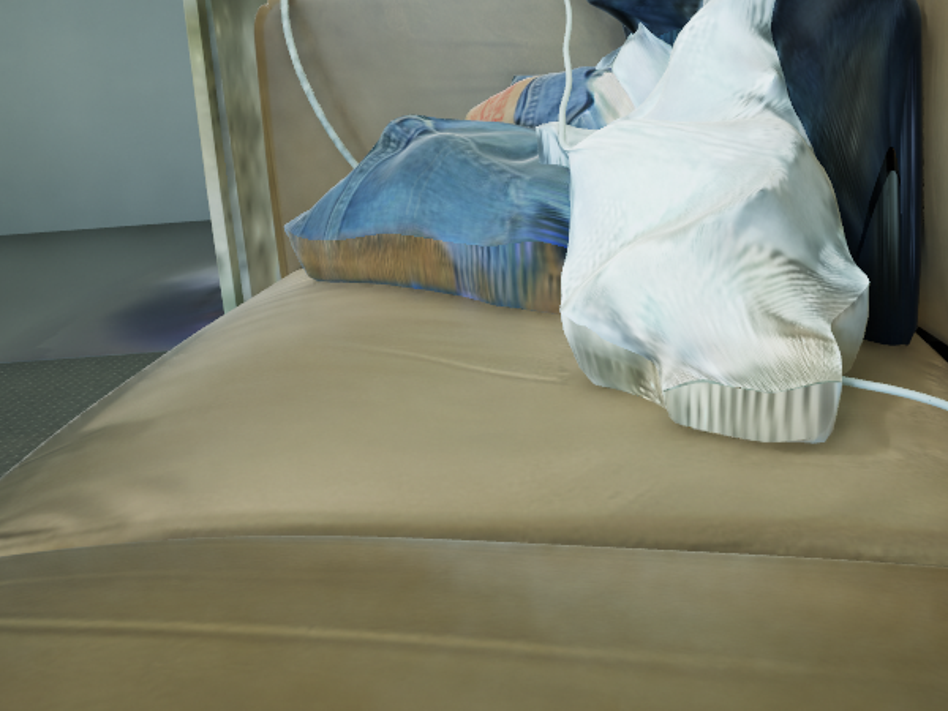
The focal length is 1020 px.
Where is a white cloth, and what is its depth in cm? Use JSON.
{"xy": [699, 300], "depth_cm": 47.7}
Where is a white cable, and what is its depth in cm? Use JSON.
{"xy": [307, 87], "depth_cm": 87.4}
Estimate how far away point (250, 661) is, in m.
0.245
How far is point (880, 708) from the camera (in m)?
0.253
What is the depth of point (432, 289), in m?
0.654
